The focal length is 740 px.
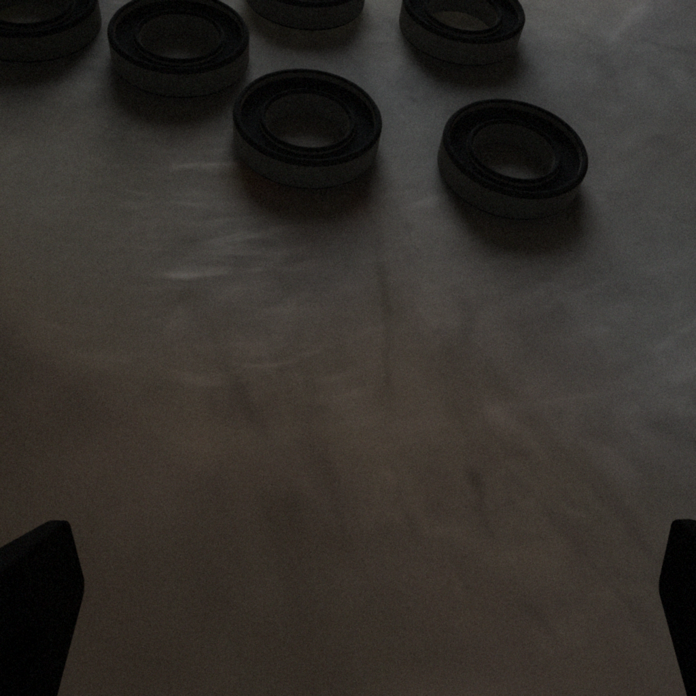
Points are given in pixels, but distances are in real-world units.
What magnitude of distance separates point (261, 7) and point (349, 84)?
0.095 metres

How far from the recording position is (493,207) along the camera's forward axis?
35.7 cm

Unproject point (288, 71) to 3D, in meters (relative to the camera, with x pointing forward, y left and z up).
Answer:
(0.382, 0.031, 0.143)

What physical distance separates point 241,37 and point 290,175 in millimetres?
106

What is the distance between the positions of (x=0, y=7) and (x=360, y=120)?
21.5cm

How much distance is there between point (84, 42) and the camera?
1.308 ft

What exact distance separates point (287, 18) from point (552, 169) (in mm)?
182

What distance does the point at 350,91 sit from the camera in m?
0.385

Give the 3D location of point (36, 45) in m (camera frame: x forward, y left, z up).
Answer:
(0.382, 0.161, 0.156)

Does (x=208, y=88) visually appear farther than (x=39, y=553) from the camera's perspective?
Yes

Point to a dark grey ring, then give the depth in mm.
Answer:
(313,173), 349 mm

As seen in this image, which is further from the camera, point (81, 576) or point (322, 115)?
point (322, 115)

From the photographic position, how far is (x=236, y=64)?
38.9cm

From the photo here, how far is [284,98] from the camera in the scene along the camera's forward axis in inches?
14.87

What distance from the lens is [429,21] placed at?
1.424 ft

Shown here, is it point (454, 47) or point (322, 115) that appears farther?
point (454, 47)

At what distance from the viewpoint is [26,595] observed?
9.8 centimetres

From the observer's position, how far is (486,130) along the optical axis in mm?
383
